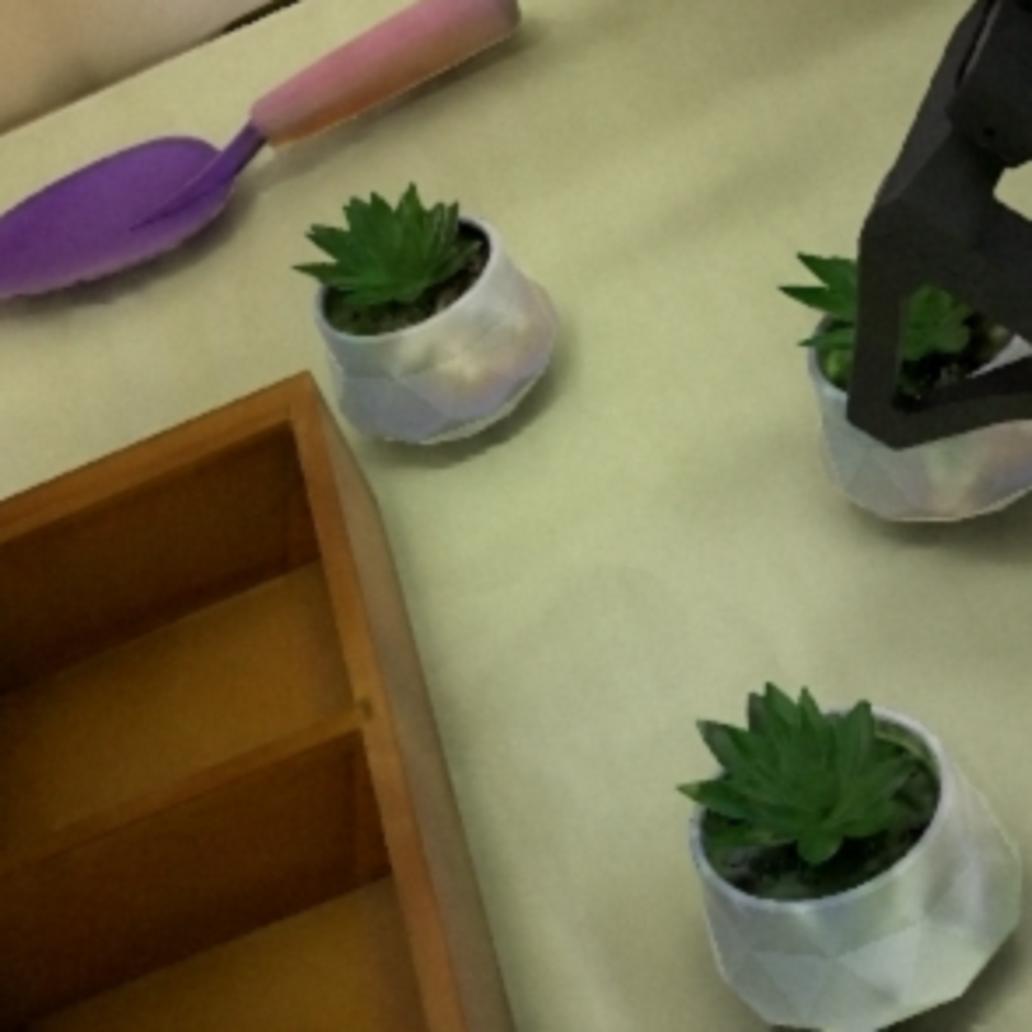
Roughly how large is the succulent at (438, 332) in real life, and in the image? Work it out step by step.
Actual span ≈ 6.7 cm
Edge pixels: (396, 206), (472, 433)
Span in pixels = √((472 - 396)² + (433 - 206)²) = 239 px
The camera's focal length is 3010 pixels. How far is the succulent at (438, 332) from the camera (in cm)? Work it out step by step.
Depth = focal length · actual span / span in pixels = 3010 · 6.7 / 239 = 84.4 cm
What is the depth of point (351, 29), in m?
1.045
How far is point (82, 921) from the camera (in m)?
0.696
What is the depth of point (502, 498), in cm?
80.2
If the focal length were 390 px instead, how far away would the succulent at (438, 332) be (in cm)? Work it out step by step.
Depth = focal length · actual span / span in pixels = 390 · 6.7 / 239 = 10.9 cm
